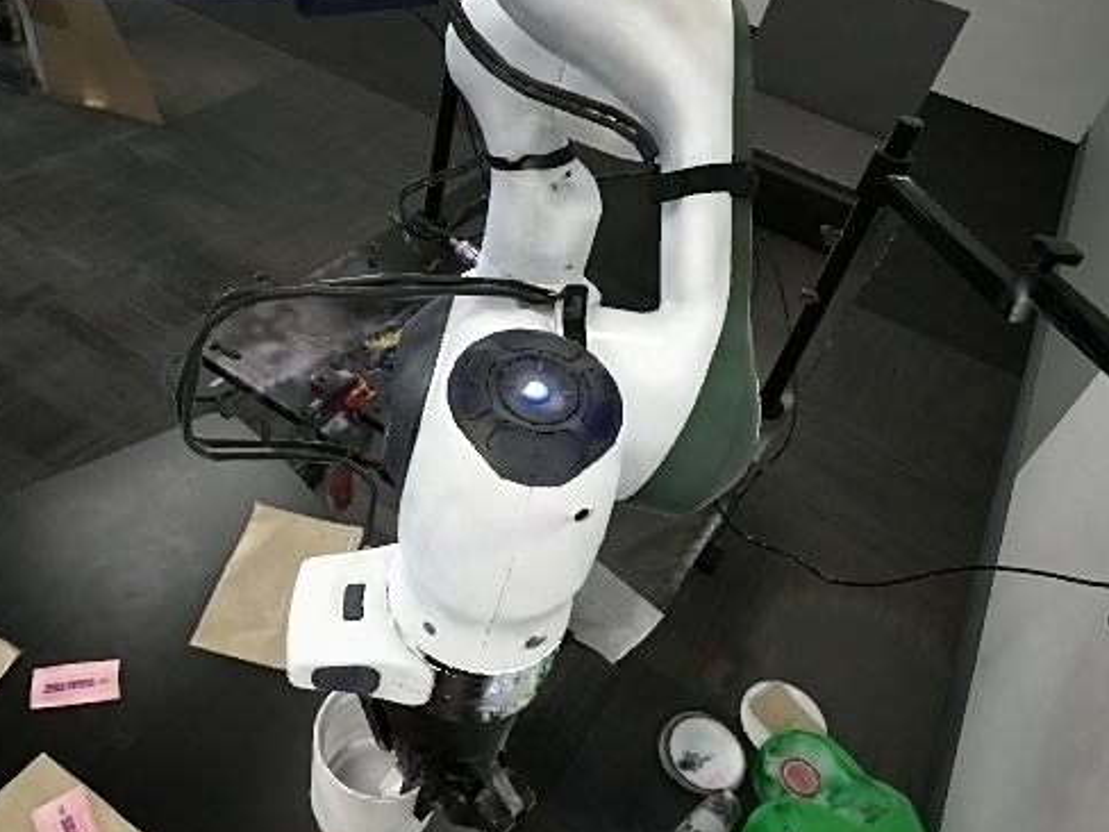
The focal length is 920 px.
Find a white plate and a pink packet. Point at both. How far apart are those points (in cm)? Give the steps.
White plate: at (696, 760), depth: about 186.1 cm
Pink packet: at (92, 676), depth: about 72.3 cm
Difference in the image plane: about 87.7 cm
Depth difference = 186.1 - 72.3 = 113.8 cm
Total distance = sqrt(difference in the image plane^2 + depth difference^2) = sqrt(87.7^2 + 113.8^2) = 143.7 cm
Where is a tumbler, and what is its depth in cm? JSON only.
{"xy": [719, 814], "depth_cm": 171.4}
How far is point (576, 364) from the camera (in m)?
0.357
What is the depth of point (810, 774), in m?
1.828
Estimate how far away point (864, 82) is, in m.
1.569
